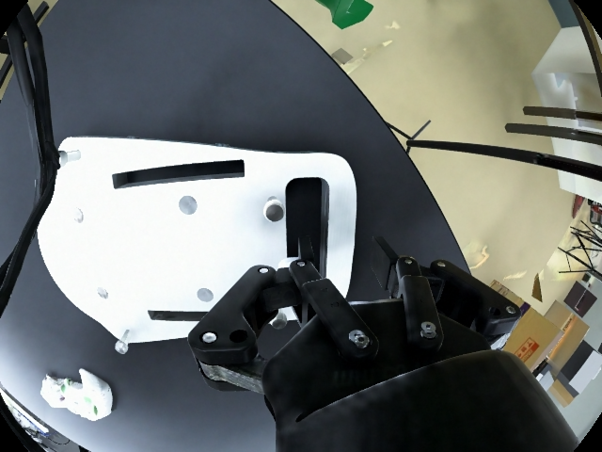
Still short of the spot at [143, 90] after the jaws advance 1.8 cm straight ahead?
no
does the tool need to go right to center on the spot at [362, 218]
yes
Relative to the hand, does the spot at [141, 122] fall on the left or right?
I'm going with left.
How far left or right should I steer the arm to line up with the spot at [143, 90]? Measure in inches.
Approximately 5.5 in to the left.
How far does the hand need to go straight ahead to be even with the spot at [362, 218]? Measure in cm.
Still 2.5 cm.
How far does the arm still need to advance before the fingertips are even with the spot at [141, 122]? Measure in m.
0.007 m more.
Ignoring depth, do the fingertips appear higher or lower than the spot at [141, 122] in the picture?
In the picture, the fingertips appear lower than the spot at [141, 122].
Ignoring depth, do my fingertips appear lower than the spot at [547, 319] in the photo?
No.
